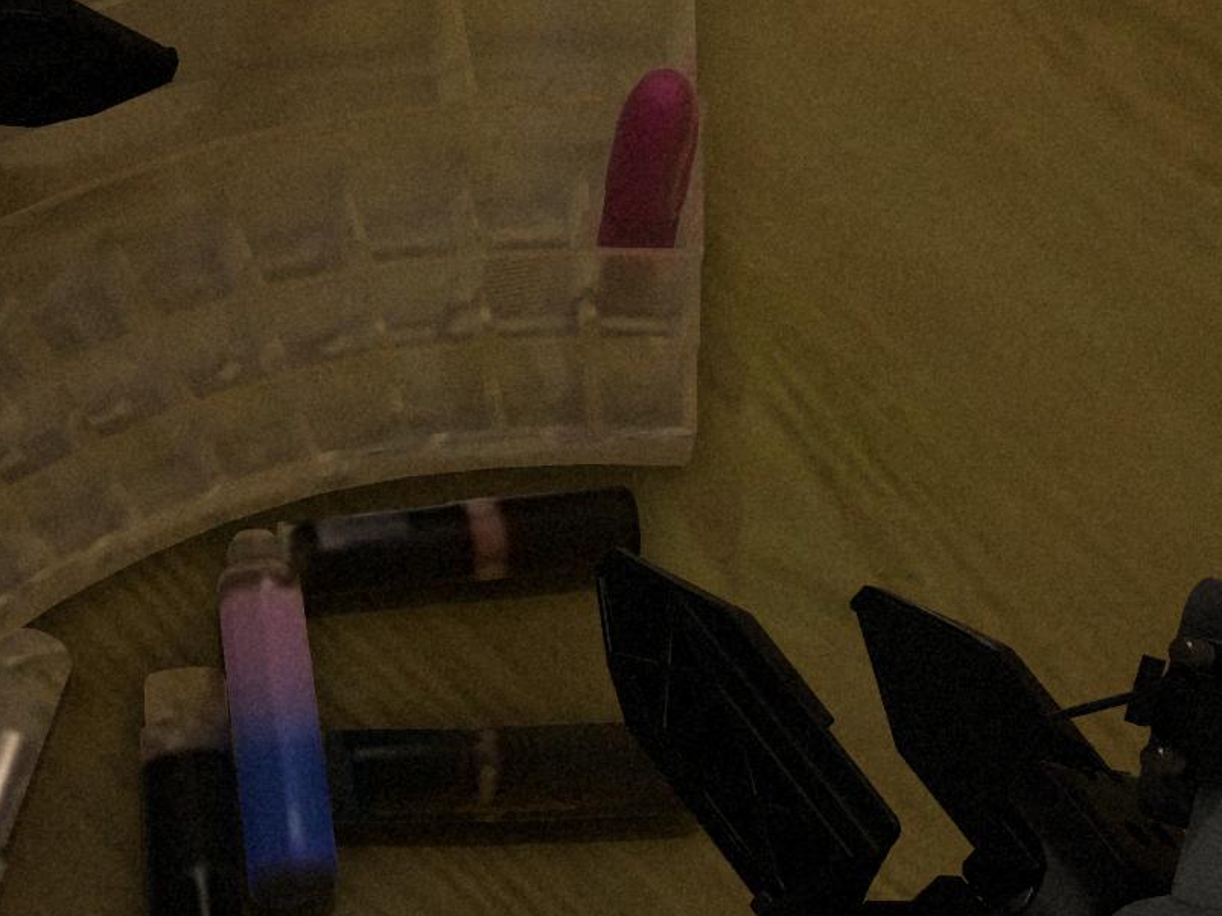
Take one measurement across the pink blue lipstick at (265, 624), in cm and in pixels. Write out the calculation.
True size ~ 1.9 cm
Edge pixels: (222, 630), (305, 620)
Size in the image = sqrt((305 - 222)**2 + (630 - 620)**2) = 84 px
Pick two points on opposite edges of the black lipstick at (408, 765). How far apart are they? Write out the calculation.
True size ~ 2.0 cm
Edge pixels: (408, 729), (410, 823)
Size in the image = sqrt((410 - 408)**2 + (823 - 729)**2) = 94 px
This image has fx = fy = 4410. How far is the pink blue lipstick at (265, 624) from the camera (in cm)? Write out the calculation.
Depth = focal length * true size / size in the image = 4410 * 1.9 / 84 = 99.8 cm
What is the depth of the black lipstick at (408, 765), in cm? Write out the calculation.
Depth = focal length * true size / size in the image = 4410 * 2.0 / 94 = 93.8 cm
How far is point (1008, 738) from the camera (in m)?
0.822
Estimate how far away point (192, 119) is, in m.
1.049
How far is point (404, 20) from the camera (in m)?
1.058
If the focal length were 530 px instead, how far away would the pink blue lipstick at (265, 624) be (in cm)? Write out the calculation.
Depth = focal length * true size / size in the image = 530 * 1.9 / 84 = 12.0 cm
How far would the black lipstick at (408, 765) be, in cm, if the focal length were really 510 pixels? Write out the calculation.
Depth = focal length * true size / size in the image = 510 * 2.0 / 94 = 10.9 cm
